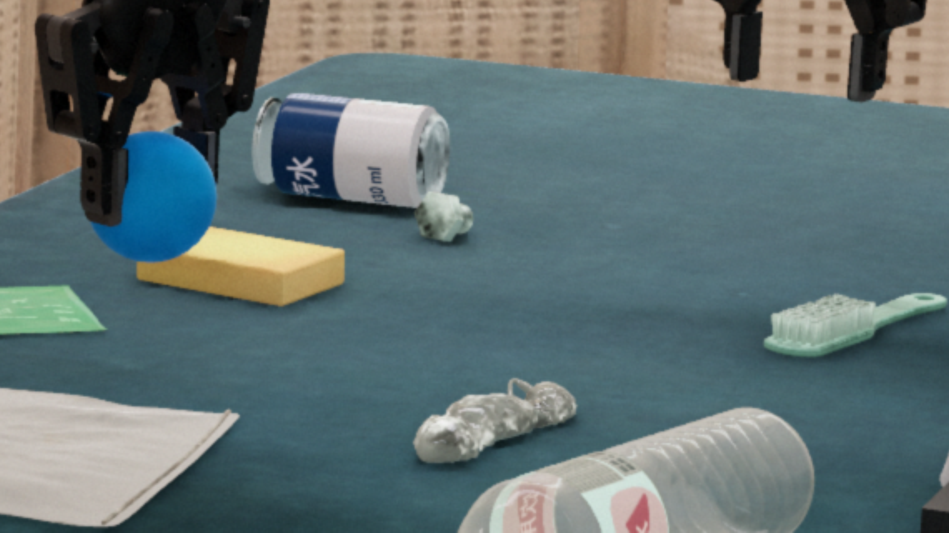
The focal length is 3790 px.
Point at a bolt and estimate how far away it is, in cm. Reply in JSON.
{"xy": [438, 222], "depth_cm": 226.4}
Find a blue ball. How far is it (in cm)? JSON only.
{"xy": [154, 195], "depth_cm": 179.5}
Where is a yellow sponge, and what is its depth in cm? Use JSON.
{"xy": [273, 278], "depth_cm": 209.7}
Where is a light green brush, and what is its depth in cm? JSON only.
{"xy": [836, 313], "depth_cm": 205.2}
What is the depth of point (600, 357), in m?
2.019
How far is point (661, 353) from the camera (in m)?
2.030
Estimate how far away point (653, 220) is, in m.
2.347
